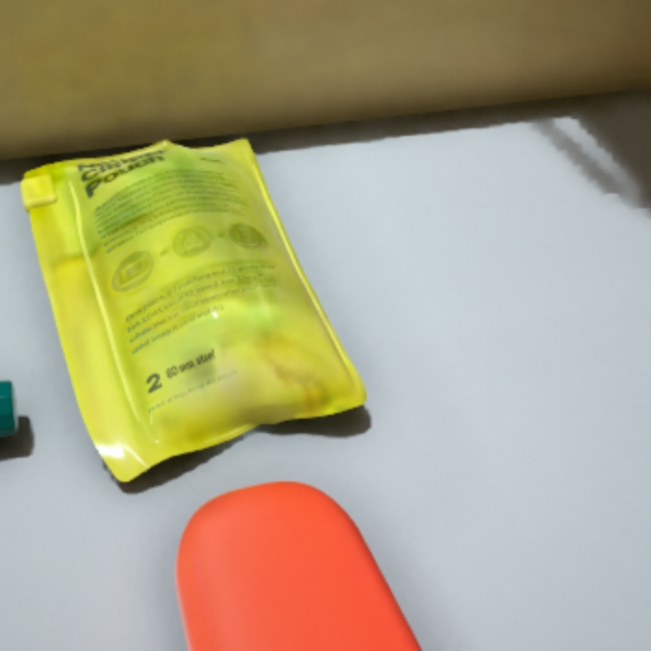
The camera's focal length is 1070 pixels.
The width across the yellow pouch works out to six centimetres.
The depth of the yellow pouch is twenty-three centimetres.
